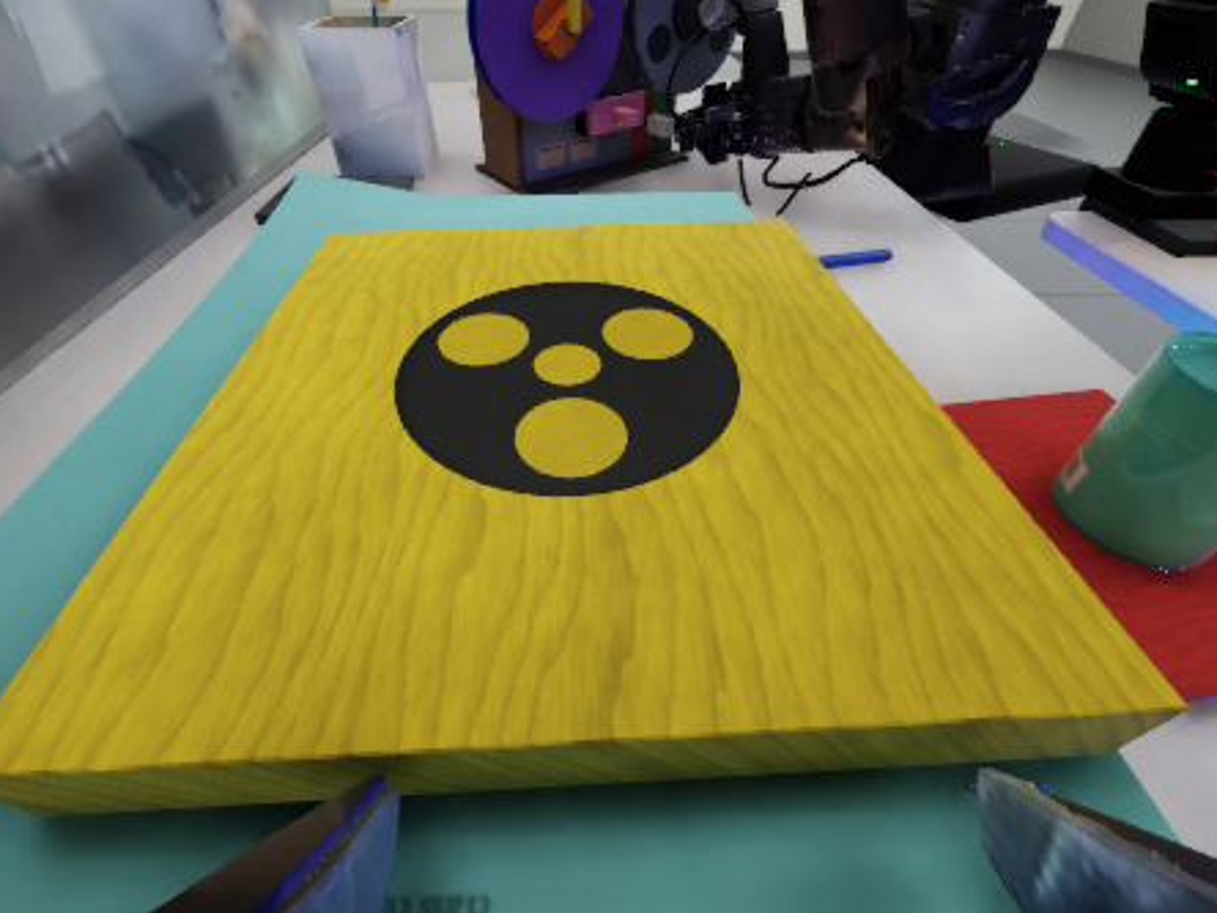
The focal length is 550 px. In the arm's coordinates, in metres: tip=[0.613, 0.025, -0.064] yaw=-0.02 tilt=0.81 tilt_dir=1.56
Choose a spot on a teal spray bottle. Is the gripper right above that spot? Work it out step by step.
Teal spray bottle: at (1144, 456)
Spot straight below the gripper: (655, 834)
Offset right in the image ≈ 0.174 m
Offset up in the image ≈ 0.106 m
Image right, in the arm's axes = (cos(yaw), sin(yaw)) = (cos(-0.02), sin(-0.02)) = (1.000, -0.020)
Image up, in the arm's axes = (-sin(yaw), cos(yaw)) = (0.020, 1.000)
Move = offset right · image right + offset up · image up = 0.174 · (1.000, -0.020) + 0.106 · (0.020, 1.000) = (0.176, 0.103) m
Target = tip + move = (0.613, 0.025) + (0.176, 0.103) = (0.789, 0.128) m
Length of the move = √(0.176² + 0.103²) = 0.204 m
Lined up (within 0.02 m)? 0.204 ≥ 0.02, so no
